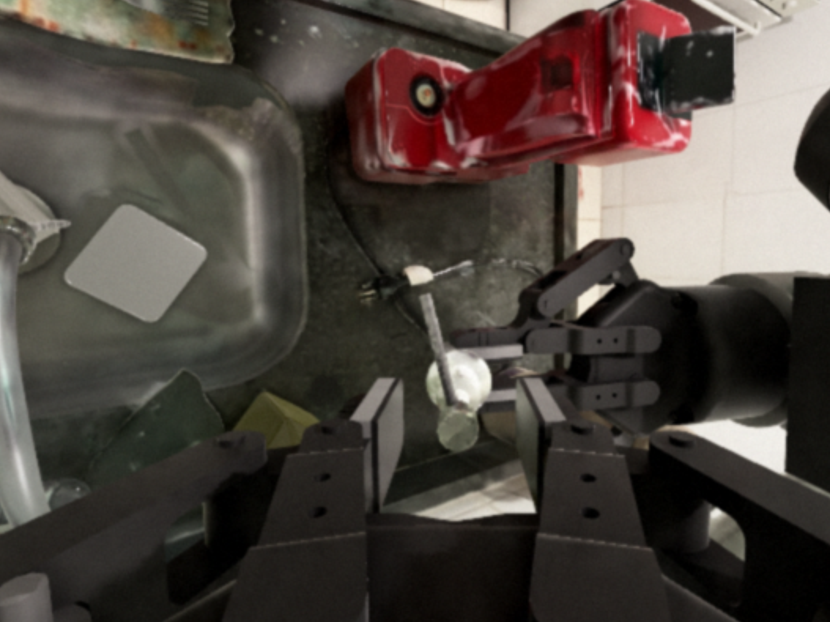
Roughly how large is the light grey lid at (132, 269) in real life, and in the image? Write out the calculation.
True span ≈ 10.7 cm
Edge pixels: (111, 305), (161, 222)
Span in the image = √((161 - 111)² + (305 - 222)²) = 97 px
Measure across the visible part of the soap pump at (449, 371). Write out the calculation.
True span ≈ 2.7 cm
Edge pixels: (426, 373), (488, 368)
Span in the image = √((488 - 426)² + (373 - 368)²) = 62 px
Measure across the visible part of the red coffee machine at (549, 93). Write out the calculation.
True span ≈ 35.2 cm
Edge pixels: (349, 130), (735, 60)
Span in the image = √((735 - 349)² + (130 - 60)²) = 392 px
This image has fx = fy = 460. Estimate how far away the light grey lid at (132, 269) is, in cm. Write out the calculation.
Depth = focal length · true span / span in the image = 460 · 10.7 / 97 = 50.7 cm
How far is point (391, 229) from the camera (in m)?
0.560
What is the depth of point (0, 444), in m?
0.206
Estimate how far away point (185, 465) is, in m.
0.082
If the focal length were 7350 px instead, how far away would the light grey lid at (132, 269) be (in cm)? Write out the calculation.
Depth = focal length · true span / span in the image = 7350 · 10.7 / 97 = 810.8 cm
